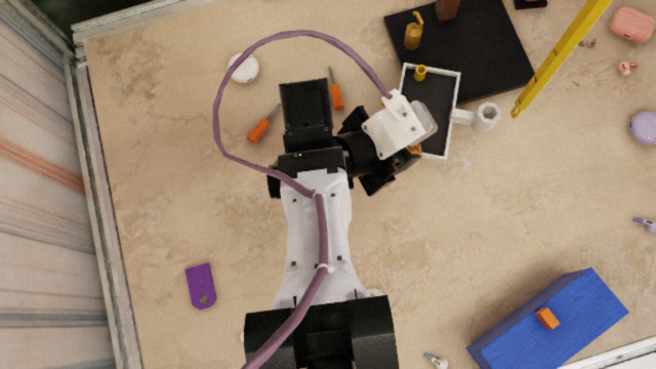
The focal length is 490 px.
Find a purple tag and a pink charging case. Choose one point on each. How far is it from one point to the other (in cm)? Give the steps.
Purple tag: pixel (205, 284), depth: about 71.6 cm
Pink charging case: pixel (625, 24), depth: about 76.8 cm
Difference in the image plane: about 75.2 cm
Depth difference = 76.8 - 71.6 = 5.2 cm
Total distance = sqrt(difference in the image plane^2 + depth difference^2) = sqrt(75.2^2 + 5.2^2) = 75.4 cm
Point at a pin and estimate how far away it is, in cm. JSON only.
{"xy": [261, 128], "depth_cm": 76.4}
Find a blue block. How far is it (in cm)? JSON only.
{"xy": [514, 341], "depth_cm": 59.7}
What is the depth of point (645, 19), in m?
0.768
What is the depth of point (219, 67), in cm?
81.5
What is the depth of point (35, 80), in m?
0.785
